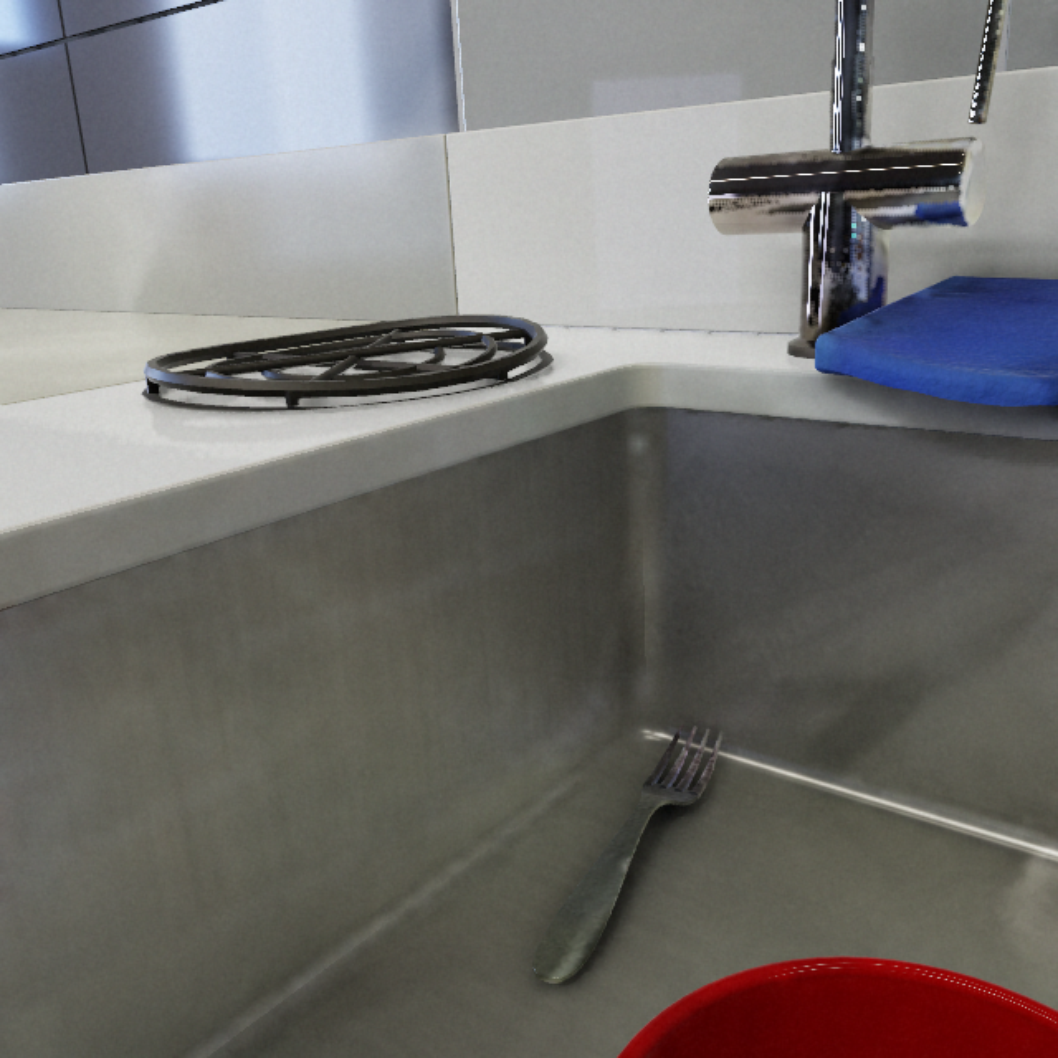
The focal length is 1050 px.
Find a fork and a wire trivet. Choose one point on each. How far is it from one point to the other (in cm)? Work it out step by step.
Fork: at (592, 896), depth ≈ 36.6 cm
Wire trivet: at (295, 384), depth ≈ 36.8 cm
Offset across the image ≈ 20.6 cm
Depth offset = 36.8 - 36.6 = 0.2 cm
Straight-line distance = sqrt(offset across the image^2 + depth offset^2) = sqrt(20.6^2 + 0.2^2) = 20.6 cm
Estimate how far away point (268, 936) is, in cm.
32.6
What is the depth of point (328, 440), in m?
0.319
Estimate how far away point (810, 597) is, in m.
0.421
